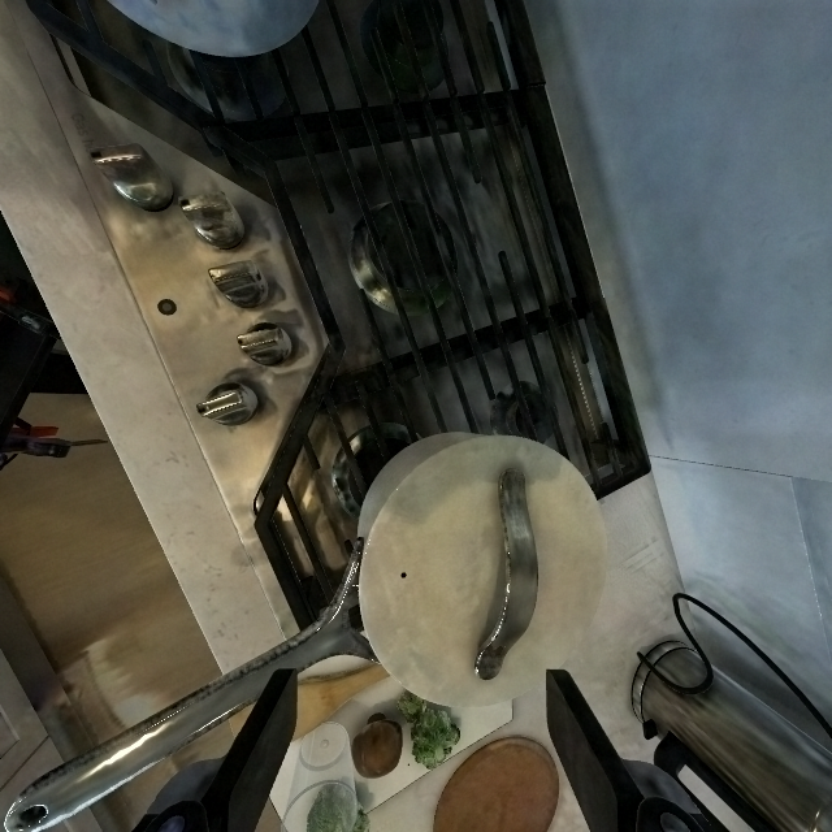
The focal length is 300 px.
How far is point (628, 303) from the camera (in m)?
0.409
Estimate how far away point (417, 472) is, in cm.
20.4
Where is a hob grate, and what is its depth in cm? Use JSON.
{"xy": [581, 263], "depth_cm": 37.3}
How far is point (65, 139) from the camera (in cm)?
27.8
